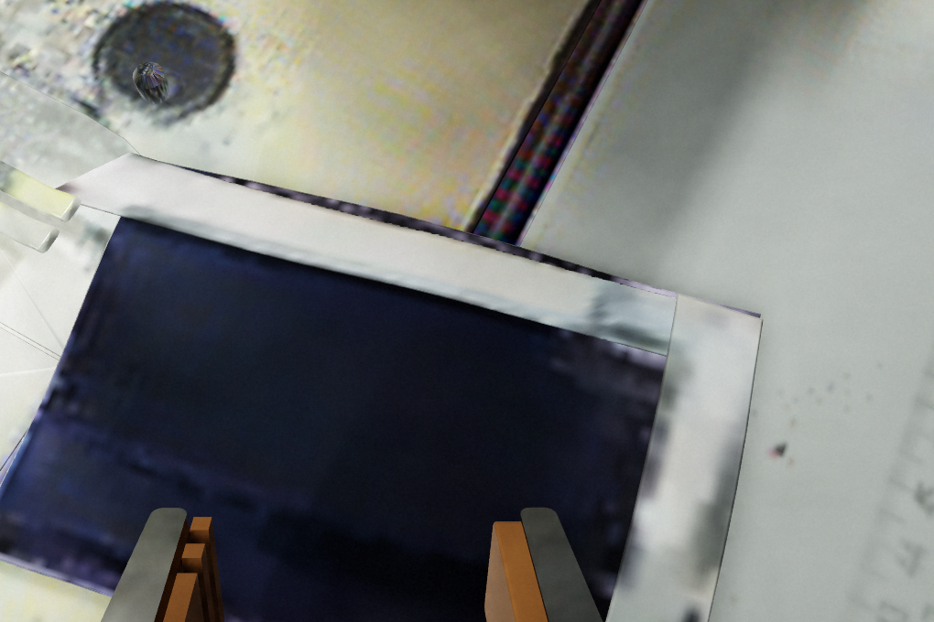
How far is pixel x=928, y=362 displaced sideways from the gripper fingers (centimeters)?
Right by 9.4 centimeters
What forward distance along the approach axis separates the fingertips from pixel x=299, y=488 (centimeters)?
2.6 centimeters
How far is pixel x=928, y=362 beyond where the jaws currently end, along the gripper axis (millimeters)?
42 millimeters
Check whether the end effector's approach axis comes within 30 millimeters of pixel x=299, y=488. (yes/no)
Yes
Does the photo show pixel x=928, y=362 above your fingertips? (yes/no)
Yes
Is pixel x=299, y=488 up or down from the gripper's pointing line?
Down
